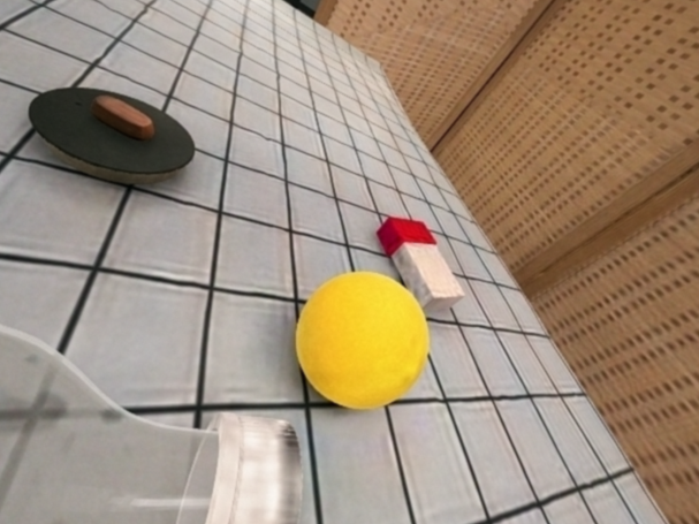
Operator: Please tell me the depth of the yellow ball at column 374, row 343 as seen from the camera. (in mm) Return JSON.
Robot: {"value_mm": 98}
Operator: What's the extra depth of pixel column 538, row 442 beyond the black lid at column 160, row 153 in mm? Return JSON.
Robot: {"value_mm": 26}
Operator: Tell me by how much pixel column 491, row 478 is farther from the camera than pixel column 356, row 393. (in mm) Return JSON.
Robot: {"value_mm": 41}
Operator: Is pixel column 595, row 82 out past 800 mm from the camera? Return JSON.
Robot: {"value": false}
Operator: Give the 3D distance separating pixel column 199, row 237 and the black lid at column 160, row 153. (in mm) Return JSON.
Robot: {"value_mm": 44}
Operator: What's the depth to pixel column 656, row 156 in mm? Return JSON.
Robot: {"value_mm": 437}
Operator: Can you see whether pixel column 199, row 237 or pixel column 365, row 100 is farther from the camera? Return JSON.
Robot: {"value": "pixel column 365, row 100"}
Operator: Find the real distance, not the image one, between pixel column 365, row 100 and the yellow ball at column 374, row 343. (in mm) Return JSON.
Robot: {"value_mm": 419}
